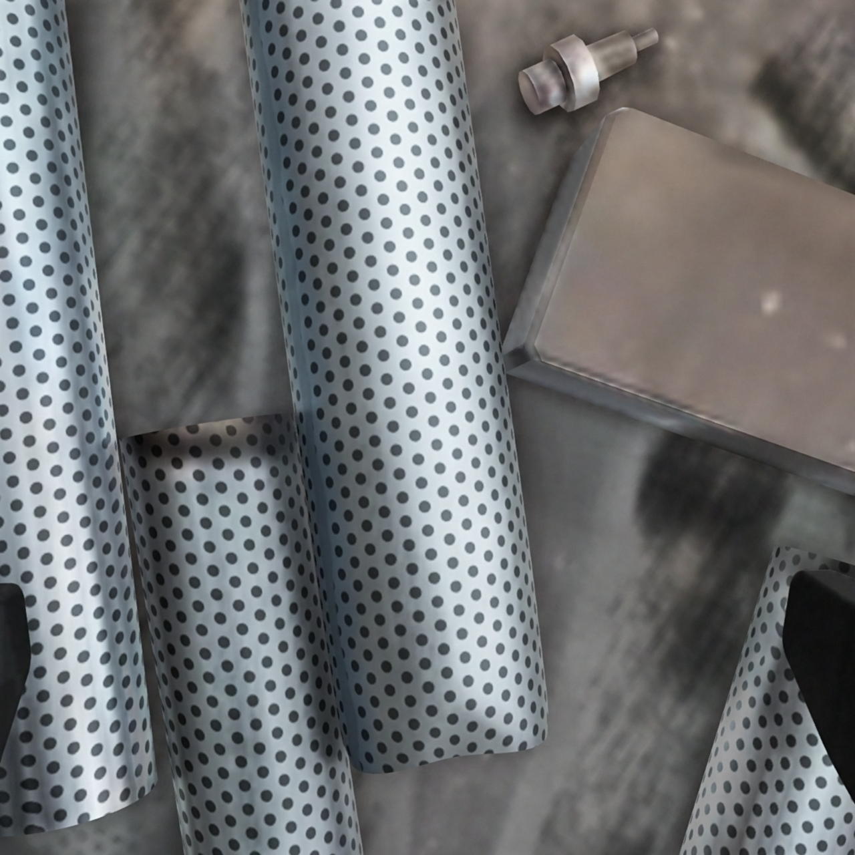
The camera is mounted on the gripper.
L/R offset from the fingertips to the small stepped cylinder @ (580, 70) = right by 2in
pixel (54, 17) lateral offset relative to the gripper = left by 3in
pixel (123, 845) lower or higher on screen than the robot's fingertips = lower
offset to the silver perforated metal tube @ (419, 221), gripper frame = right by 0in / up by 1in / forward by 5in
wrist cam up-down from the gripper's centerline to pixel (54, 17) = up by 3in
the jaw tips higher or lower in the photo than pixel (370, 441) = lower
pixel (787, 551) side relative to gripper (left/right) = right
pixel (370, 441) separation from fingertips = 4in
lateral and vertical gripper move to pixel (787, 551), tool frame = right by 4in / down by 2in
